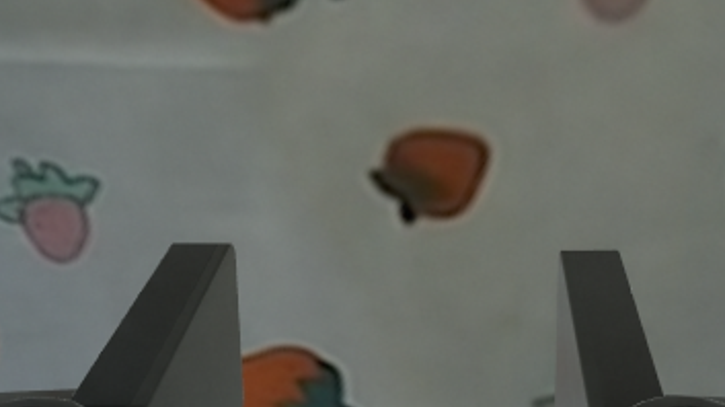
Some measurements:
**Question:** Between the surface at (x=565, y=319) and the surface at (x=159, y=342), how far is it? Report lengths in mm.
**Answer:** Approx. 41 mm

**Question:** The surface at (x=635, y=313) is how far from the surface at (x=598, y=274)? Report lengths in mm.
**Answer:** Approx. 10 mm

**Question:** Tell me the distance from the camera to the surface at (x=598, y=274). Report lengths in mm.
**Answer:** Approx. 125 mm

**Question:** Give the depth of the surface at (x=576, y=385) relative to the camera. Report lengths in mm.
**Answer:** Approx. 112 mm

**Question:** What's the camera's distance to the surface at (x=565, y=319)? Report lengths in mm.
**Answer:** Approx. 124 mm

